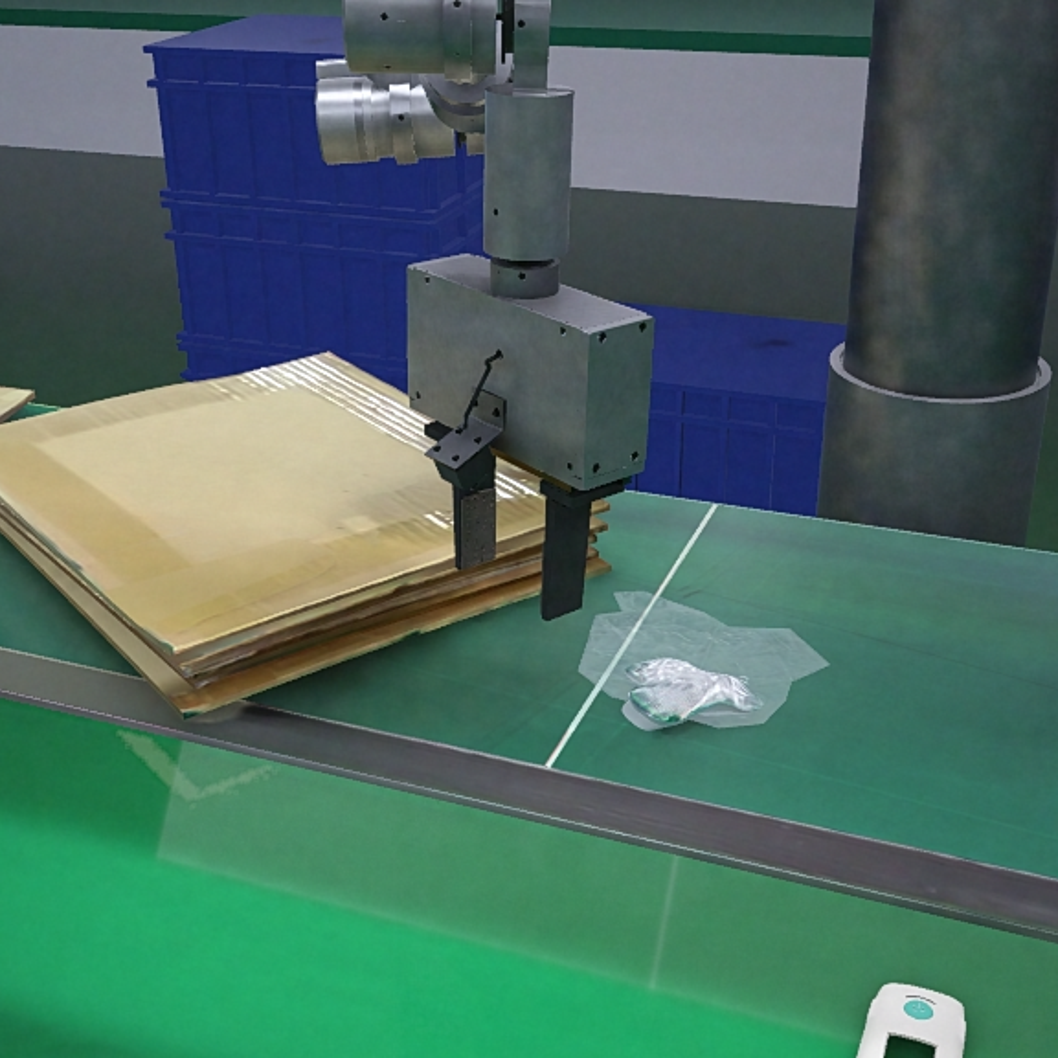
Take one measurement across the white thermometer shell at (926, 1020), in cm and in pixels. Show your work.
Physical span: about 4.0 cm
Edge pixels: (867, 1020), (963, 1020)
Apparent span = 963 - 867 = 96 px
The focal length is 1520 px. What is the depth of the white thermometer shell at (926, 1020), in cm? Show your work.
Depth = focal length * physical span / apparent span = 1520 * 4.0 / 96 = 63.3 cm
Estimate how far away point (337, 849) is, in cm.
75.9
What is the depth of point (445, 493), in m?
1.010
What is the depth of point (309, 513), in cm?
98.7
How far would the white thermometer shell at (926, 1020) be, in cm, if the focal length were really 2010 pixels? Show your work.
Depth = focal length * physical span / apparent span = 2010 * 4.0 / 96 = 83.8 cm
